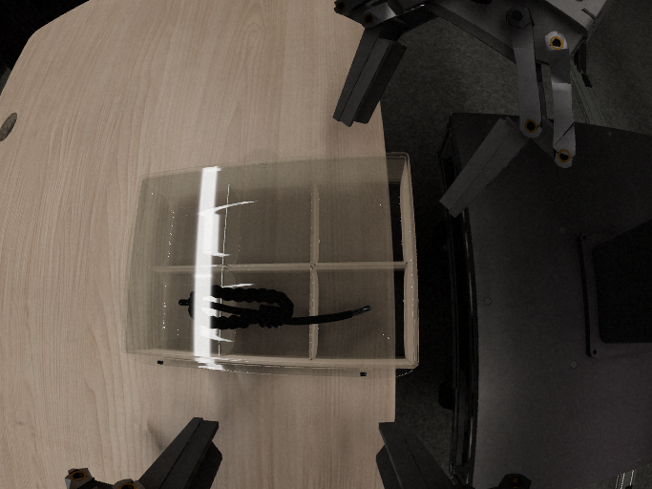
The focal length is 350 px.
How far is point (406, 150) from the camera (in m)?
0.906
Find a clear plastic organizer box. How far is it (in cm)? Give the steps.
Pixel: (316, 260)
Edge pixels: (269, 374), (276, 153)
Span in the image = √((276 − 269)² + (374 − 153)²) = 221 px
True span ≈ 12.9 cm
Depth = focal length × true span ÷ span in the image = 350 × 12.9 ÷ 221 = 20.4 cm
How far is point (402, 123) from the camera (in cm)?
92.3
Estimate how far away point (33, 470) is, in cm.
25.0
